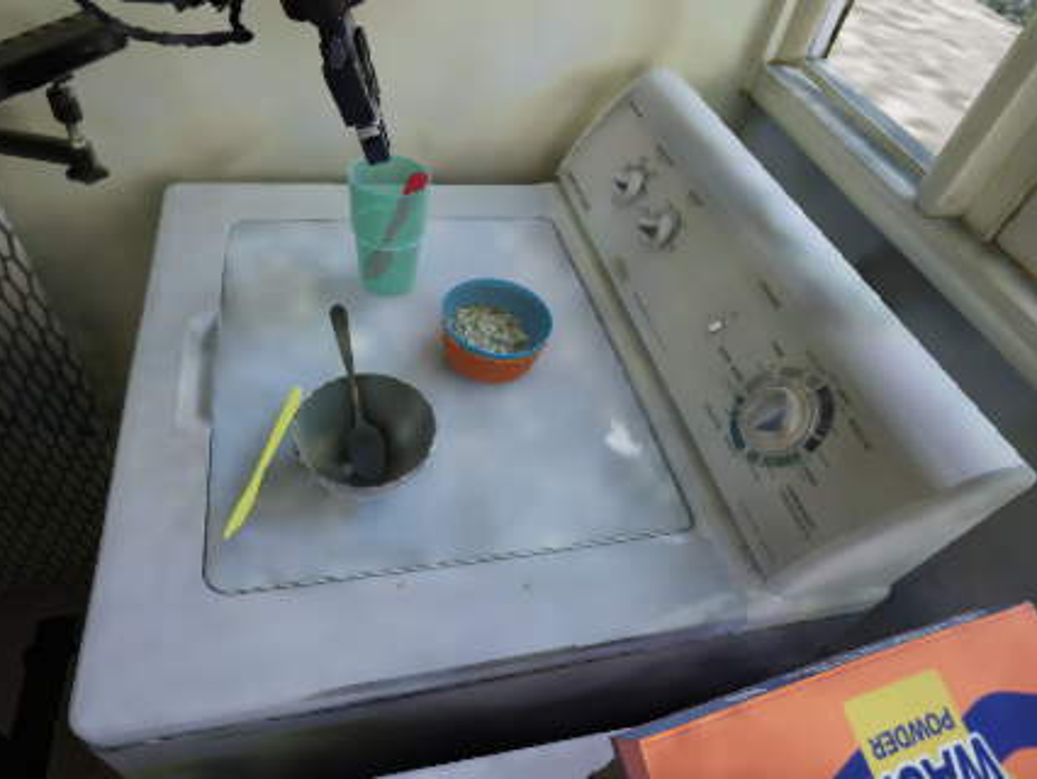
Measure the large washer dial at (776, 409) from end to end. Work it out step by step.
Real size ≈ 6.0 cm
Edge pixels: (776, 382), (776, 450)
Size in pixels = 450 - 382 = 68 px
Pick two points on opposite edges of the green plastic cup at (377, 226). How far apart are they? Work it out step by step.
Real size ≈ 7.9 cm
Edge pixels: (351, 226), (425, 226)
Size in pixels = 425 - 351 = 74 px
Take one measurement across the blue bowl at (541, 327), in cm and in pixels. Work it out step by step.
Real size ≈ 11.7 cm
Edge pixels: (443, 318), (551, 318)
Size in pixels = 551 - 443 = 108 px
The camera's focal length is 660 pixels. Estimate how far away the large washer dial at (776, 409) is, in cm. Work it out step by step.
Distance from the camera = focal length · real size / size in pixels = 660 · 6.0 / 68 = 58.2 cm
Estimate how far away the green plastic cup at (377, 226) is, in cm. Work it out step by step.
Distance from the camera = focal length · real size / size in pixels = 660 · 7.9 / 74 = 70.5 cm
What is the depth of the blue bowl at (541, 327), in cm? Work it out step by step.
Distance from the camera = focal length · real size / size in pixels = 660 · 11.7 / 108 = 71.5 cm
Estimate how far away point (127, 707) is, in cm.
45.9
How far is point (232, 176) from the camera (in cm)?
94.6
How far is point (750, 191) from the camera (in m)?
0.71
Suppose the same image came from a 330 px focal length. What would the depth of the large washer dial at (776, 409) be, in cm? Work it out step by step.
Distance from the camera = focal length · real size / size in pixels = 330 · 6.0 / 68 = 29.1 cm
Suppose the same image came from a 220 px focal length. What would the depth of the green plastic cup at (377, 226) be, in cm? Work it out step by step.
Distance from the camera = focal length · real size / size in pixels = 220 · 7.9 / 74 = 23.5 cm
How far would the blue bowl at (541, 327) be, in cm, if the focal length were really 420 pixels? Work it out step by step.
Distance from the camera = focal length · real size / size in pixels = 420 · 11.7 / 108 = 45.5 cm
